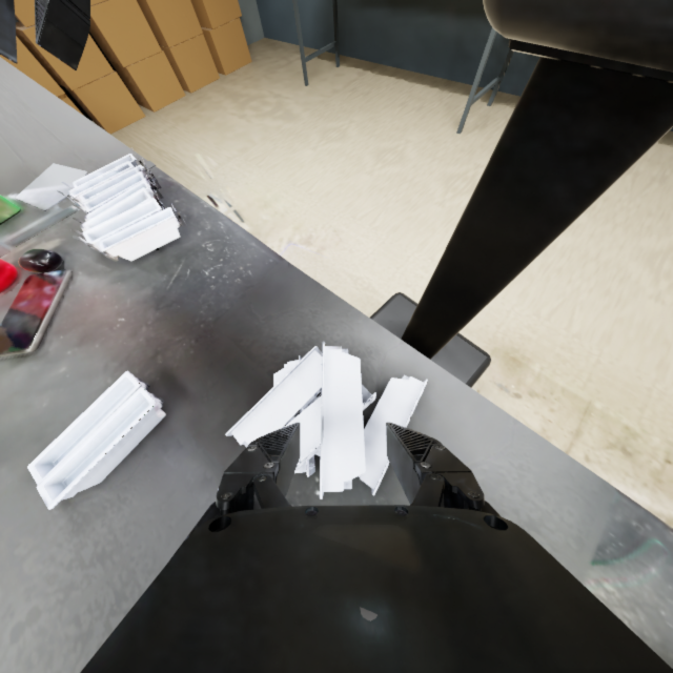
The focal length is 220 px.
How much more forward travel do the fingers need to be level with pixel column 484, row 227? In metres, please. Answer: 0.19 m.
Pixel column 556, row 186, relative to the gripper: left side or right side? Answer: Right.
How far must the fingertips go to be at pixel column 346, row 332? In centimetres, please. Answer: 17 cm.
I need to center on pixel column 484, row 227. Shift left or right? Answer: Right.
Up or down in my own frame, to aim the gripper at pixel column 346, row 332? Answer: Up.
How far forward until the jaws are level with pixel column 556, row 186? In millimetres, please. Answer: 89 mm.
